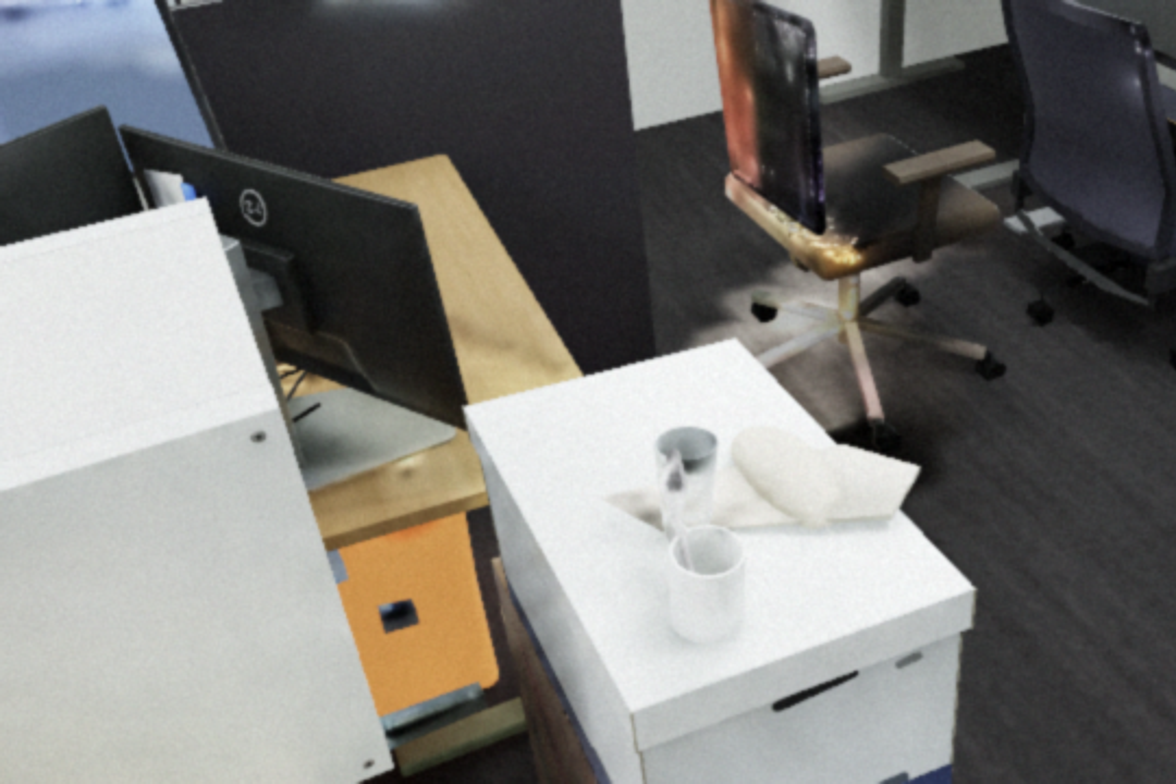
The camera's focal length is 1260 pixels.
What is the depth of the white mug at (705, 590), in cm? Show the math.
Actual size ≈ 10.2 cm
Endpoints: (705, 525), (705, 644)
Apparent size = 644 − 525 = 119 px
Distance from the camera = focal length × actual size ÷ apparent size = 1260 × 10.2 ÷ 119 = 108.0 cm
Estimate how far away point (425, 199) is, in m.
2.38
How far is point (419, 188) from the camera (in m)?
2.42
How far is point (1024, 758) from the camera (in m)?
2.15
